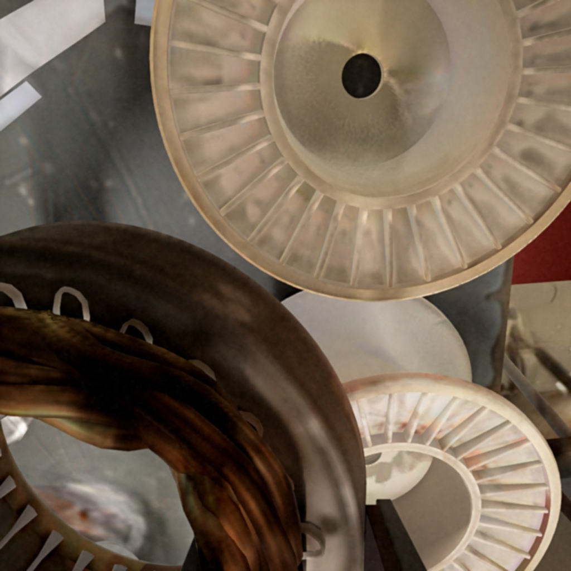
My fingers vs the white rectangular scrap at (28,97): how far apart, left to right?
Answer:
Roughly 11.3 cm left for the white rectangular scrap at (28,97).
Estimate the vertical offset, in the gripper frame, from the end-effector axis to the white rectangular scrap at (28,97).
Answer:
Approximately 13.5 cm up.
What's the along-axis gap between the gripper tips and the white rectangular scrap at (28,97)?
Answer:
Around 11.3 cm to go.
